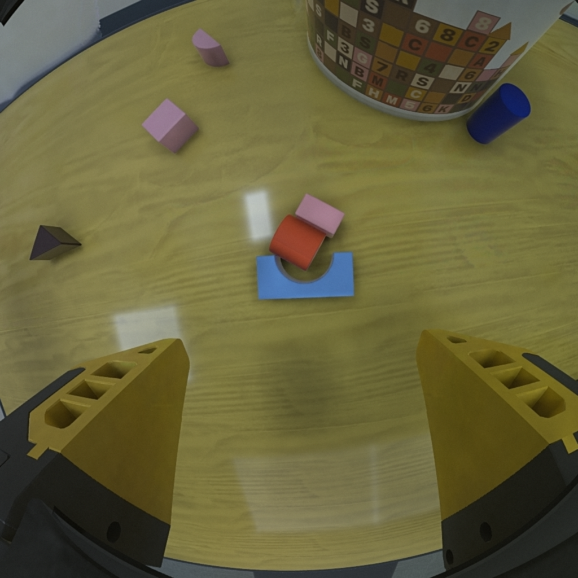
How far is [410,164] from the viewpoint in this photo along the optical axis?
7.76 inches

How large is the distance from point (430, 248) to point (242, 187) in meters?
0.148

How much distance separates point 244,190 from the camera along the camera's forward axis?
0.211m

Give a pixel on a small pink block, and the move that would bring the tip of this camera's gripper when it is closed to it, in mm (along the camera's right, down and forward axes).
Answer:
[329,223], offset (22, -60, 82)

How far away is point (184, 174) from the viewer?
0.214 meters

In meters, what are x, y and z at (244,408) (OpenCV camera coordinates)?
(-0.037, 0.098, 0.225)

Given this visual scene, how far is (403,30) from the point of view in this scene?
0.341ft

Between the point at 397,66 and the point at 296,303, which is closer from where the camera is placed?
the point at 397,66

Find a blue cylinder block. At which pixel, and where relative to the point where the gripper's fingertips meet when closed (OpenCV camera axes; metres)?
(515, 106), offset (0.149, -0.143, 0.033)

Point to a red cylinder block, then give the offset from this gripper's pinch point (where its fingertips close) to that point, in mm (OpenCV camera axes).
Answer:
[300, 247], offset (4, -45, 85)

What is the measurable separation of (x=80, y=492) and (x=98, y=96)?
34.1cm

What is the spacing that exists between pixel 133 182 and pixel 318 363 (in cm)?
21.6

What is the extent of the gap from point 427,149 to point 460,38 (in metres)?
0.105

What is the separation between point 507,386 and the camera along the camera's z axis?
0.062 meters

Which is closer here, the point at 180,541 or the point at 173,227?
the point at 173,227

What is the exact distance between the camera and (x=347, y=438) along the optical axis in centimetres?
21.9

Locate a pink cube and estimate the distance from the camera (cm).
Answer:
(170,127), 18.3 cm

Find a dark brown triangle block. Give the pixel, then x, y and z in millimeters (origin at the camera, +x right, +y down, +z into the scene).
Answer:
(46, 248), at (-221, -37, 203)

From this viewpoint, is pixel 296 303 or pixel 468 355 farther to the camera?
pixel 296 303

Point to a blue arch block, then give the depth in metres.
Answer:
(274, 277), 0.185 metres

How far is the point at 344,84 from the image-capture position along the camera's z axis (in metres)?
0.187

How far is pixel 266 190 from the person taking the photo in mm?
210

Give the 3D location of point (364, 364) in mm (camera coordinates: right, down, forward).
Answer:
(57, 57, 213)
